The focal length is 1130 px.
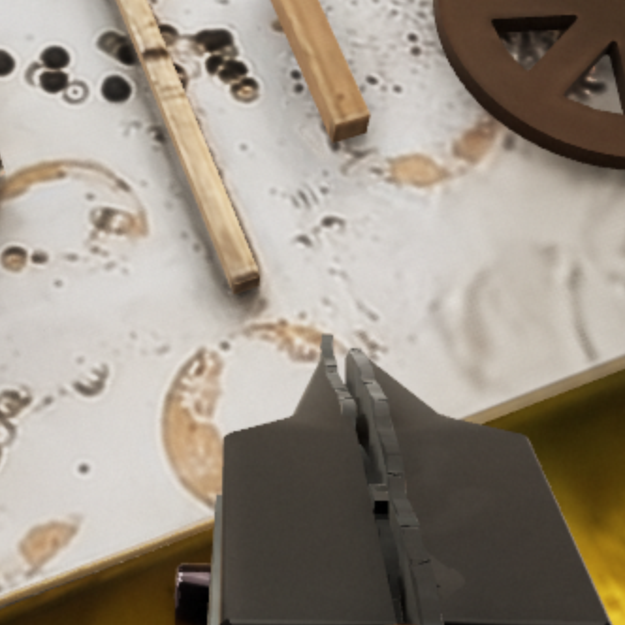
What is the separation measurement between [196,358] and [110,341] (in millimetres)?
28

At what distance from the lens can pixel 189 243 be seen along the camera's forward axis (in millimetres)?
365

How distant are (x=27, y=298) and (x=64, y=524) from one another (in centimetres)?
7.4

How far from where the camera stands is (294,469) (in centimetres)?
8.9

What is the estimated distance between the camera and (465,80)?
15.42 inches

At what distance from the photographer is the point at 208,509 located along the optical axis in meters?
0.329

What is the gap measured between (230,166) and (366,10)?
0.079 meters

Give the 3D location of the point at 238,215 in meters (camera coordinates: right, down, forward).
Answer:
(-0.024, -0.032, 0.370)

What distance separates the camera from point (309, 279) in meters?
0.362

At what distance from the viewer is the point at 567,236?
37.4cm

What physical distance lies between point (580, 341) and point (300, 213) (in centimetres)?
9.7

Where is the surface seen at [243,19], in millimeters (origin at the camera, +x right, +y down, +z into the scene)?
(-24, -103, 401)

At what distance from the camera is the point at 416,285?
364mm

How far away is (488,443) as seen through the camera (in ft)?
0.304
